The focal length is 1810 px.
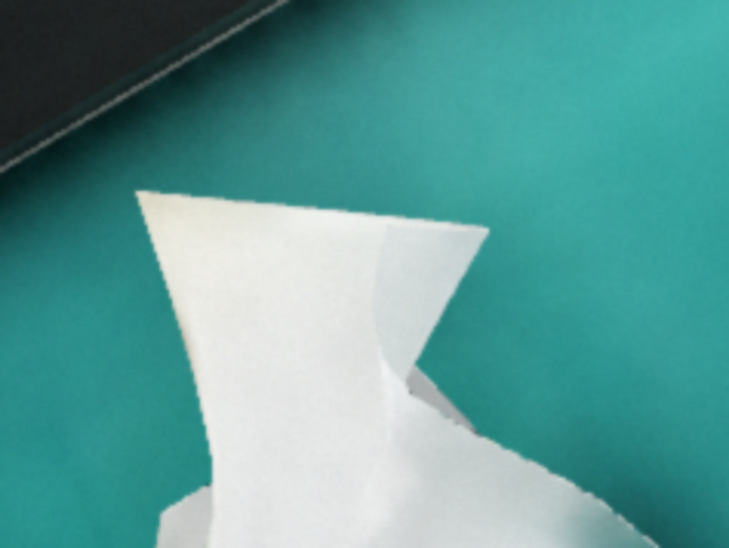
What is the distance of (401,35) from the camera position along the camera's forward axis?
14.3cm

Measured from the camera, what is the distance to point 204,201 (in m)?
0.10

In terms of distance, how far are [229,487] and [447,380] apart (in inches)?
1.92

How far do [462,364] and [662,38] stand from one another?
1.22 inches

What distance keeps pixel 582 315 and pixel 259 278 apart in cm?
5.3

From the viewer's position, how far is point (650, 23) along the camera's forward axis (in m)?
0.14

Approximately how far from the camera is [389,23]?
14.3 centimetres

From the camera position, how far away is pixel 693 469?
14.8 cm

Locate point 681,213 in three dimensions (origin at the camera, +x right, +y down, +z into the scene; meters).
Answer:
(0.025, -0.005, 0.144)

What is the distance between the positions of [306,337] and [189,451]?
0.183 feet

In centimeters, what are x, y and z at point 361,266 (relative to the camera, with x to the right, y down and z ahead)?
(0.0, 0.0, 9.8)

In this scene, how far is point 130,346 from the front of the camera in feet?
0.49

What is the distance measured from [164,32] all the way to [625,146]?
0.04 meters

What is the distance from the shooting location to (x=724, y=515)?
148 millimetres

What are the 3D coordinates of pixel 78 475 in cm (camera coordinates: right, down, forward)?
(-2.3, 1.7, 15.1)

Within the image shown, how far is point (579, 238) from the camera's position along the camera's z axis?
0.14 meters

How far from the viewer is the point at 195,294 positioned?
0.326ft
